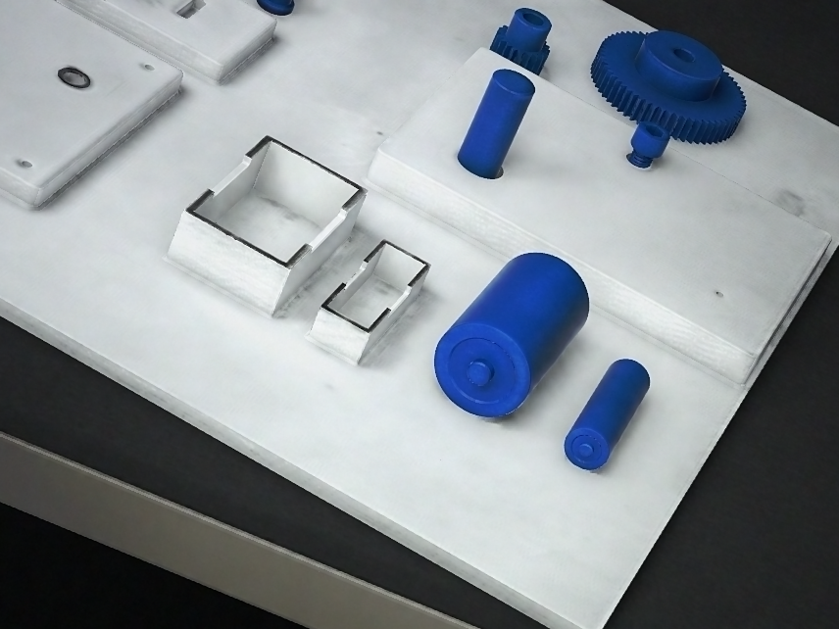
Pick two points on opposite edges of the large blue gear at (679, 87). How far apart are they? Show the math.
True span ≈ 6.2 cm
Edge pixels: (596, 52), (742, 114)
Apparent span = √((742 - 596)² + (114 - 52)²) = 159 px
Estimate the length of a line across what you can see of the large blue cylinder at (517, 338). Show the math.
True span ≈ 3.3 cm
Edge pixels: (474, 300), (550, 368)
Apparent span = √((550 - 474)² + (368 - 300)²) = 102 px
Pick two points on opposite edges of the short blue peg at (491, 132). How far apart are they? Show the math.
True span ≈ 3.9 cm
Edge pixels: (473, 174), (518, 72)
Apparent span = √((518 - 473)² + (174 - 72)²) = 111 px
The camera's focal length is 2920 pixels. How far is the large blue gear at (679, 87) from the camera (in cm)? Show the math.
Depth = focal length × true span / apparent span = 2920 × 6.2 / 159 = 113.9 cm
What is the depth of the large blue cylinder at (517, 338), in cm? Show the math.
Depth = focal length × true span / apparent span = 2920 × 3.3 / 102 = 94.5 cm
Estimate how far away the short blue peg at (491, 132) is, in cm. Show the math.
Depth = focal length × true span / apparent span = 2920 × 3.9 / 111 = 102.6 cm
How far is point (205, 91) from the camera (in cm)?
103.2
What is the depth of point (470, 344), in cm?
92.3
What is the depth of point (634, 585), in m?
0.903
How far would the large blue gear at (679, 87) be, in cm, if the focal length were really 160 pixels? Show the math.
Depth = focal length × true span / apparent span = 160 × 6.2 / 159 = 6.2 cm
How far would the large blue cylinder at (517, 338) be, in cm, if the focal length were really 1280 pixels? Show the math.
Depth = focal length × true span / apparent span = 1280 × 3.3 / 102 = 41.4 cm
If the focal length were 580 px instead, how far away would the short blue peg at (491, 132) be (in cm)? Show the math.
Depth = focal length × true span / apparent span = 580 × 3.9 / 111 = 20.4 cm
